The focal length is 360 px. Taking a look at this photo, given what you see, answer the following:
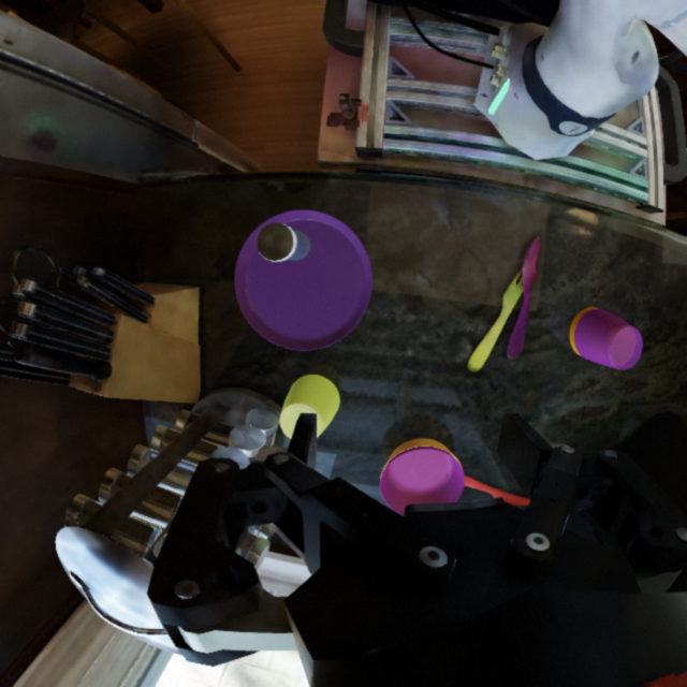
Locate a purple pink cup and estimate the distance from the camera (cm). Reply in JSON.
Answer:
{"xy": [612, 332], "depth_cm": 35.0}

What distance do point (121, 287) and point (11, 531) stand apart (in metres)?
0.34

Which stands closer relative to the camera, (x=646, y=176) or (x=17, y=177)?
(x=17, y=177)

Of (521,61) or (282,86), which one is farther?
(282,86)

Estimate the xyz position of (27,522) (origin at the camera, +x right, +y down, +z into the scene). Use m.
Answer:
(-0.401, 0.227, 0.285)

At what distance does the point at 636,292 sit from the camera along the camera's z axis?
1.353 feet

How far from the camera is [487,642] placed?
0.03 metres

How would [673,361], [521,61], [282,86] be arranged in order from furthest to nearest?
1. [282,86]
2. [673,361]
3. [521,61]

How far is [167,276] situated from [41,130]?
0.30 metres

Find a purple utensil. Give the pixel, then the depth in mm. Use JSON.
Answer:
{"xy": [529, 279], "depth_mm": 427}

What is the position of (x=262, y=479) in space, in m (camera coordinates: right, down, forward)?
(-0.026, 0.043, 0.106)

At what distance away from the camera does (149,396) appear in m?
0.39

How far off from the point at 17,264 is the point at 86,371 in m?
0.17

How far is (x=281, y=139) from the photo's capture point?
1.28m

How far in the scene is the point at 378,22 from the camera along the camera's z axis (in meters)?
0.39

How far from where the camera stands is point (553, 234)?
1.366 ft

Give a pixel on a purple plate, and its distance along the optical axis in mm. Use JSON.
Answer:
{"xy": [305, 306], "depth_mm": 481}

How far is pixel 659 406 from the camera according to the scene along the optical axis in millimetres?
442

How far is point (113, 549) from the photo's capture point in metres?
0.20

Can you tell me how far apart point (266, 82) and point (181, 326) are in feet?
4.39
